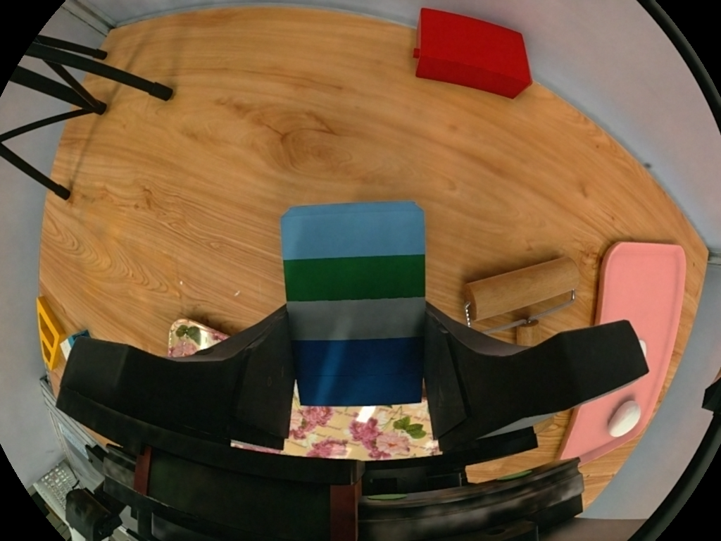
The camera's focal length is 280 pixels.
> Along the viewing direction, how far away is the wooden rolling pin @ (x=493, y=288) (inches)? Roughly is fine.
Close to 8in.
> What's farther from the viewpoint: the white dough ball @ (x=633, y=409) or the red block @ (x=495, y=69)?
The white dough ball is more distant.
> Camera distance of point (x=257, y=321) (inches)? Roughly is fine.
That's 9in.
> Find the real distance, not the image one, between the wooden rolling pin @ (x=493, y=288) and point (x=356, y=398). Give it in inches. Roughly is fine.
It comes to 5in.
